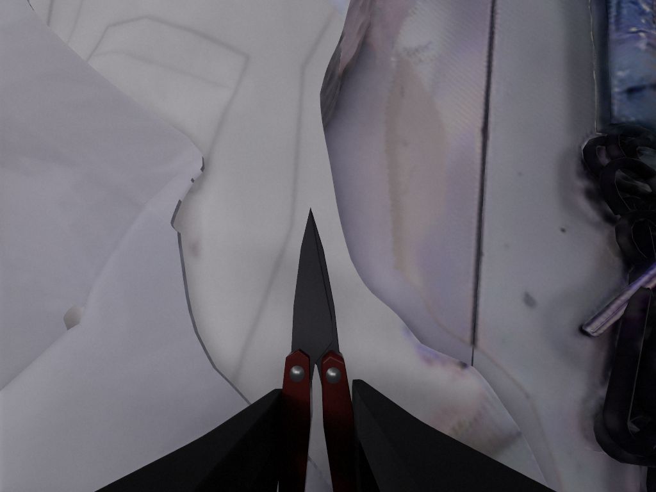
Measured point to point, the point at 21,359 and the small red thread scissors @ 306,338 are 16.9 cm apart.
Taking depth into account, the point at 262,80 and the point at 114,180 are 12.4 cm apart.
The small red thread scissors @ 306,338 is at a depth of 7.1 cm.
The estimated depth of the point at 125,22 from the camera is 18.0 cm.
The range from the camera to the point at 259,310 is 15.5 cm.
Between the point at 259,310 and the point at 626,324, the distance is 30.8 cm.
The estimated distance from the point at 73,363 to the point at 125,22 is 23.2 cm.
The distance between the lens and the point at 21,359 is 12.9 cm.
